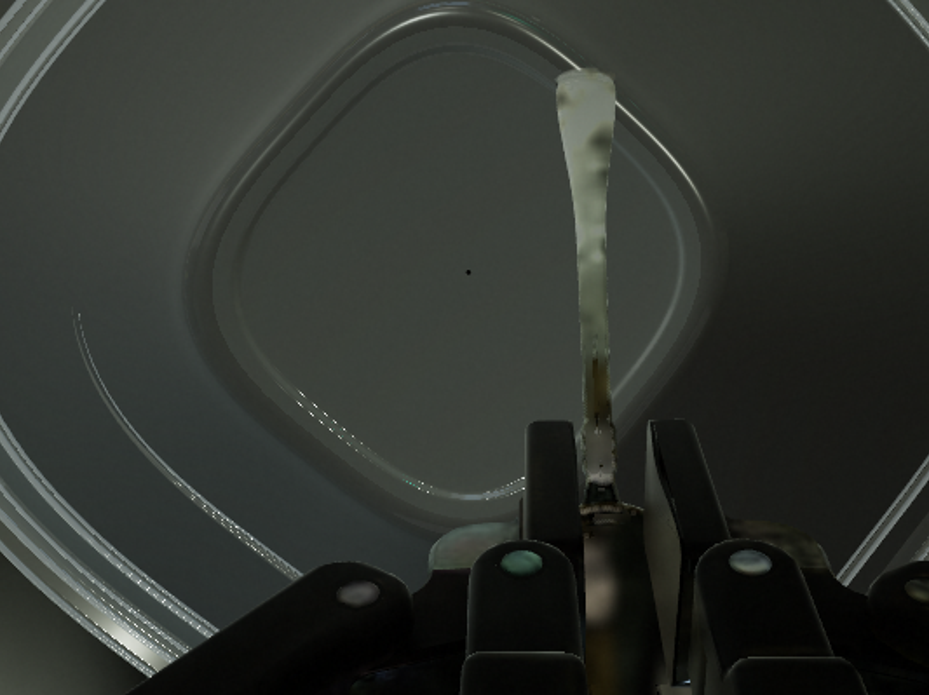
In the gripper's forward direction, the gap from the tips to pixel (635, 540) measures 1 cm.
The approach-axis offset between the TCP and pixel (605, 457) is 2 cm.
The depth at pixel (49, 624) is 24 cm.
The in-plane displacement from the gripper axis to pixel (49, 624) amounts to 11 cm to the left and 6 cm down.
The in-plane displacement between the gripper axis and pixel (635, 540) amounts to 1 cm to the right and 2 cm down.
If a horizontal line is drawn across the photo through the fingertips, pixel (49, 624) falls below it.
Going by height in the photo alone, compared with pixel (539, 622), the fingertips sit higher.
